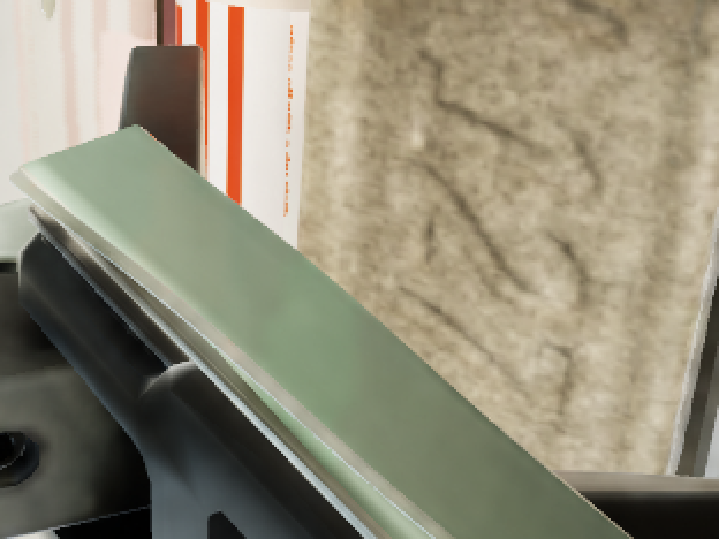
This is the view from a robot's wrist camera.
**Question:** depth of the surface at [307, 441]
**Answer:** 0.088 metres or so.

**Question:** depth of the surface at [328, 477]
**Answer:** 0.086 metres or so.

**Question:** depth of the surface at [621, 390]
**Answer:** 0.203 metres or so.

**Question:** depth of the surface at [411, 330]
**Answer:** 0.209 metres or so.

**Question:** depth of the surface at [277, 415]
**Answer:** 0.090 metres or so.

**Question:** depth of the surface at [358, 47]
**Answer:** 0.193 metres or so.

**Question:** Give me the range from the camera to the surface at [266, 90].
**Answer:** About 0.213 metres from the camera.

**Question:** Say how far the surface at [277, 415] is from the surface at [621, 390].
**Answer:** About 0.119 metres.

